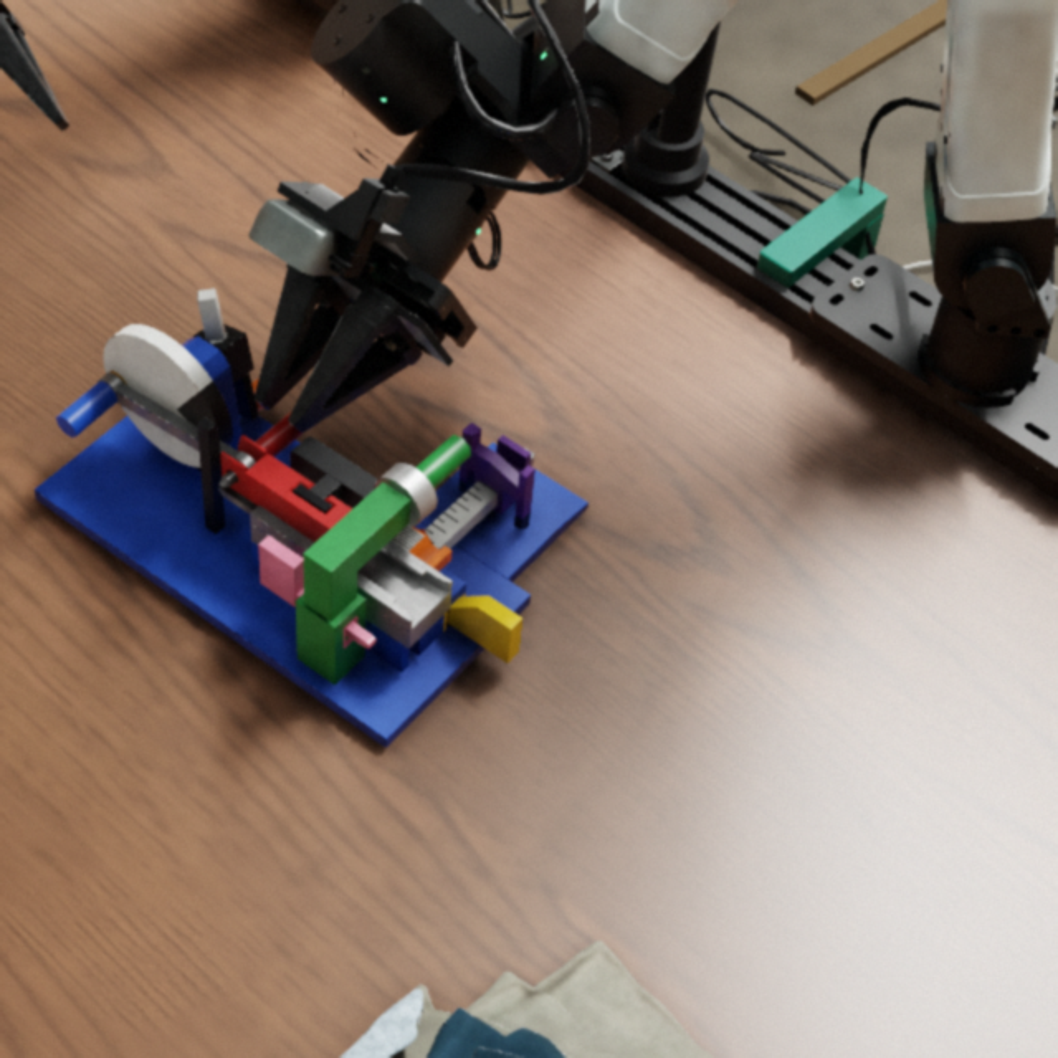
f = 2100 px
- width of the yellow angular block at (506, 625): 4.0 centimeters
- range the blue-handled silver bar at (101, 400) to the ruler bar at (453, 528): 19.9 centimeters
